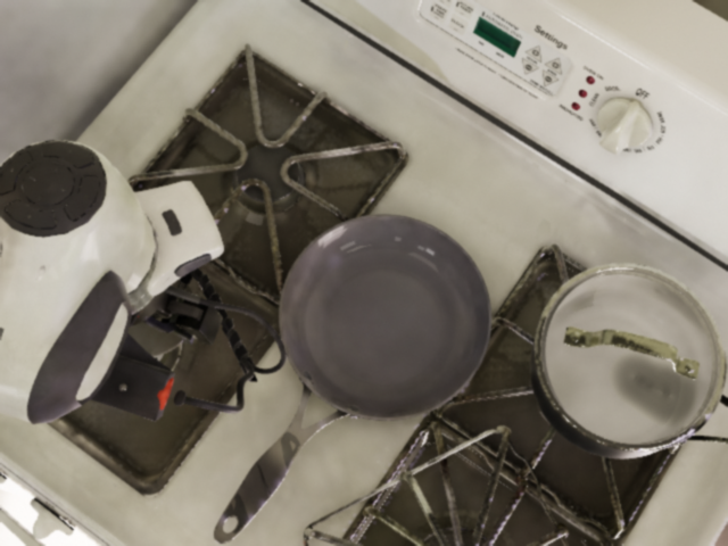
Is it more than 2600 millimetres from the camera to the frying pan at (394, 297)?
No.
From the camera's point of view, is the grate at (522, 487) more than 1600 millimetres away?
No.
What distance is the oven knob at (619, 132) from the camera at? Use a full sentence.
The distance from the camera to the oven knob at (619, 132) is 870 millimetres.
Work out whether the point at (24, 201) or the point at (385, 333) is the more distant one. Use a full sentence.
Of the point at (24, 201) and the point at (385, 333), the one farther from the camera is the point at (385, 333).
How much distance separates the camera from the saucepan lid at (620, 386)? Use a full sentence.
The depth of the saucepan lid at (620, 386) is 898 millimetres.
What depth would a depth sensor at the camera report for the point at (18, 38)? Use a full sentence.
The photo places the point at (18, 38) at a depth of 925 millimetres.
